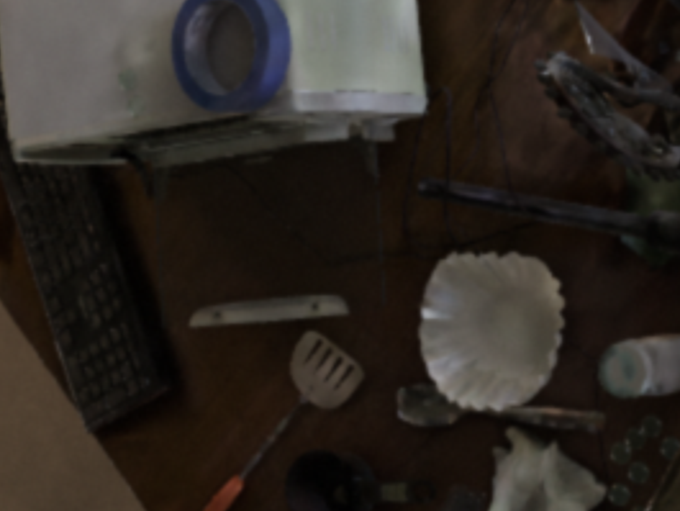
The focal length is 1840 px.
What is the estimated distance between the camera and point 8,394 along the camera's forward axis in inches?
123.83

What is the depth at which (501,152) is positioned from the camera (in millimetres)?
1622

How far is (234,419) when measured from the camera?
5.999ft

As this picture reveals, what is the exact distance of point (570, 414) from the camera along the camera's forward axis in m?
1.584

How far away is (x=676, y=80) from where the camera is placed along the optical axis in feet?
4.966

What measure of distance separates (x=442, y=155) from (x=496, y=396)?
22.9 centimetres

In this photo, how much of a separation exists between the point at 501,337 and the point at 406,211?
15.3cm

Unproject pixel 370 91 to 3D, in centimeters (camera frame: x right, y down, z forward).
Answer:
(2.6, -13.9, 156.6)

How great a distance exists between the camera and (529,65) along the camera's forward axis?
1.600 metres

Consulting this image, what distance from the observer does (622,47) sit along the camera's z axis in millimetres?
1543

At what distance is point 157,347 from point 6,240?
0.257 meters

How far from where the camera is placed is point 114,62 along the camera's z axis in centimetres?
162.5

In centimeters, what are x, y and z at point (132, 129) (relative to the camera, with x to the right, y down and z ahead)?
(-18.2, -11.0, 161.9)

